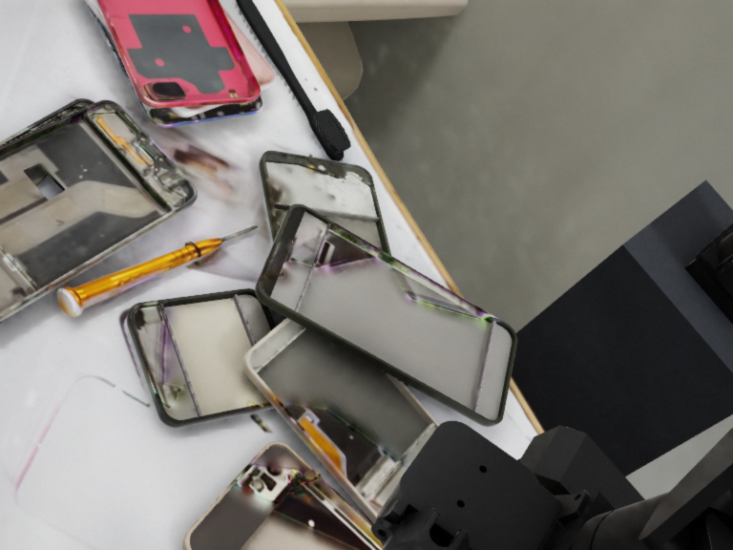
> From the small black brush @ 318,120, how far is the spot at pixel 508,549, in m? Round it. Number only.
0.33
> From the spot at pixel 123,11, how far is the spot at pixel 306,412, in m? Round it. Number only.
0.26
> From the small orange screwdriver @ 85,296, how far is the spot at pixel 535,521, in m? Round it. Number only.
0.24
